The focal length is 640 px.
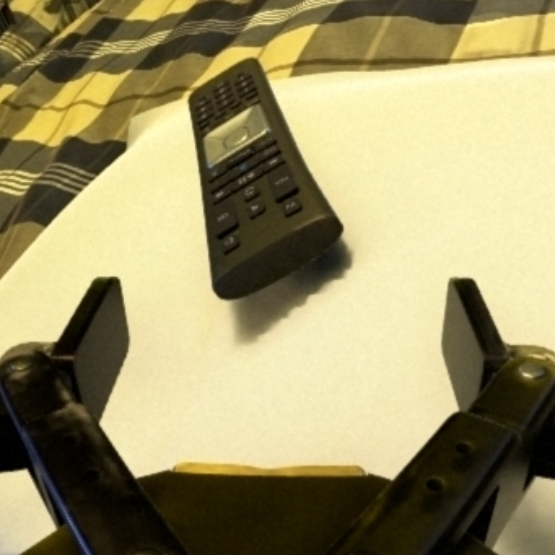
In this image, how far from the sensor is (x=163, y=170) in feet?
1.180

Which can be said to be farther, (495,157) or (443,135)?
(443,135)

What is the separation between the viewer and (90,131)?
753mm

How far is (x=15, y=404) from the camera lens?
0.105 metres

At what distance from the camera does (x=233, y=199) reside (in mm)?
258

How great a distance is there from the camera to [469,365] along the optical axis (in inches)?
5.11

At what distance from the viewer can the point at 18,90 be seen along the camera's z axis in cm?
89.8

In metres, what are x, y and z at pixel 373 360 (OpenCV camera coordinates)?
(0.031, 0.027, 0.204)

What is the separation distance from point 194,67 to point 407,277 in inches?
22.97

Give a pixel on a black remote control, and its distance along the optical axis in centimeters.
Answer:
(295, 225), 22.5 centimeters

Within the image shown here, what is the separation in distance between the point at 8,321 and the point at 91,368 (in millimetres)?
247

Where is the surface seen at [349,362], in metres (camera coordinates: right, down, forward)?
(0.023, 0.028, 0.209)

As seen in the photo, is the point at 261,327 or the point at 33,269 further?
the point at 33,269

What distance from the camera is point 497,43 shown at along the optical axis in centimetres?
50.4

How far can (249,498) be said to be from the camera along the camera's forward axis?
91 millimetres

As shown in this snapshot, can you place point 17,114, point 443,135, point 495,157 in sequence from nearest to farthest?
point 495,157
point 443,135
point 17,114

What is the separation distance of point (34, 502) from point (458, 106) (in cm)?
25.9

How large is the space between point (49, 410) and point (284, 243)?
13.2 cm
